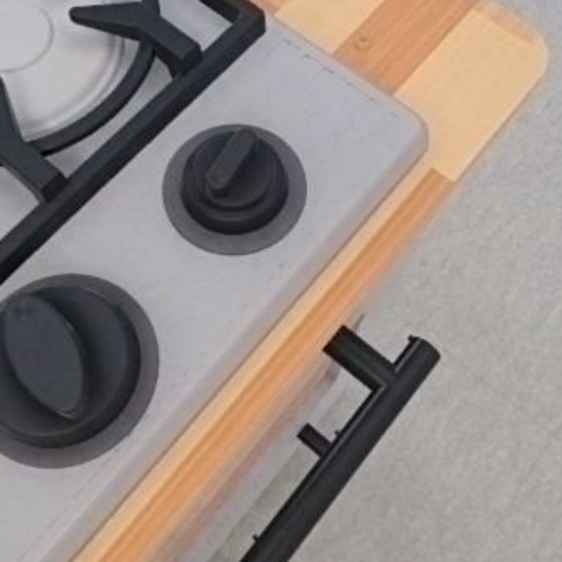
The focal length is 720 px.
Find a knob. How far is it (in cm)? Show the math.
Pixel: (92, 356)
Endpoints: (58, 285), (58, 448)
Size in pixels = 448 - 285 = 163 px
True size ≈ 4.7 cm
Distance = focal length × true size / size in pixels = 720 × 4.7 / 163 = 20.8 cm
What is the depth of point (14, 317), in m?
0.20
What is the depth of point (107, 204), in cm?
24.1
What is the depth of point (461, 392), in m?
0.75
